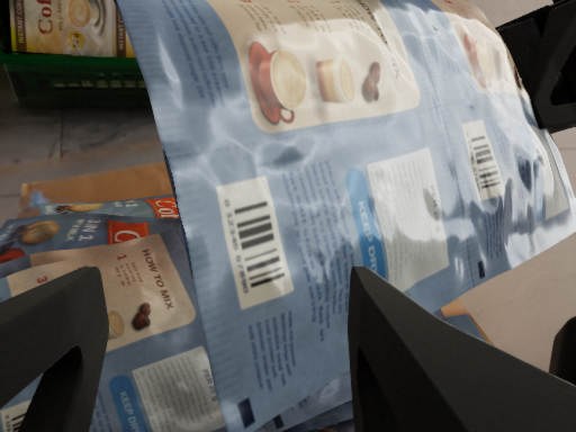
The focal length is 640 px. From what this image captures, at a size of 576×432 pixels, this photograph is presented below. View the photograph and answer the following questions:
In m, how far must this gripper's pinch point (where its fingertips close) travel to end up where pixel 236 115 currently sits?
0.07

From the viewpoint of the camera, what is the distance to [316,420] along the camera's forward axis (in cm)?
32.5

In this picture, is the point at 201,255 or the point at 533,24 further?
the point at 533,24

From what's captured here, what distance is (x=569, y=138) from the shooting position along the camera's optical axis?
1.06m

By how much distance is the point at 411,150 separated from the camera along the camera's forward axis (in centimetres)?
22.2

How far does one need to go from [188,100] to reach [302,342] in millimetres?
72

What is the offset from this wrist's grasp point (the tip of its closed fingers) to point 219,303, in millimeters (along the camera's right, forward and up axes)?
(-6, 45, -7)

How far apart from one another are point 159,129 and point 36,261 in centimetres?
24.2

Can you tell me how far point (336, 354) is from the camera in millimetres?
189

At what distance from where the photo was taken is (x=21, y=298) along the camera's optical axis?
0.287 ft

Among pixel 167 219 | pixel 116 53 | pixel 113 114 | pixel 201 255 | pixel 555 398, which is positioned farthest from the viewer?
pixel 113 114

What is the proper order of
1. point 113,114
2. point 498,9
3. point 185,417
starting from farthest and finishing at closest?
point 498,9, point 113,114, point 185,417

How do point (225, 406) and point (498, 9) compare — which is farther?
point (498, 9)

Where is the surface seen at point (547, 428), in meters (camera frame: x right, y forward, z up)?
(0.020, 0.049, -0.016)

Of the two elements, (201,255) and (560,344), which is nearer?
(201,255)

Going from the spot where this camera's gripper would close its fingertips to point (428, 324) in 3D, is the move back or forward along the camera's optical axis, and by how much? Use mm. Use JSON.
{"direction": "back", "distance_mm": 38}

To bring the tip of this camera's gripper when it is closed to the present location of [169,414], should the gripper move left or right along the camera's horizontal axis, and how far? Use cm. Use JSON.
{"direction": "left", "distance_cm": 4.5}

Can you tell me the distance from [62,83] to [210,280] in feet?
2.81

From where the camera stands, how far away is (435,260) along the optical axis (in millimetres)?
226

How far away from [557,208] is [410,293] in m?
0.13

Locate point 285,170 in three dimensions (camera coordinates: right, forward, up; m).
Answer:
(-0.001, 0.180, 0.013)

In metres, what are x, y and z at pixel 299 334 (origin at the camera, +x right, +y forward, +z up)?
(0.003, 0.176, -0.033)

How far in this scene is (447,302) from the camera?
23.0 cm

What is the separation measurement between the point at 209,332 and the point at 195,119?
5.3 centimetres

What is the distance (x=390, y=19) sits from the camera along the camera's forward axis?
0.23m

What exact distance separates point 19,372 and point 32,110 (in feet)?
3.28

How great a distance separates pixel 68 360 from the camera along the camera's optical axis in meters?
0.10
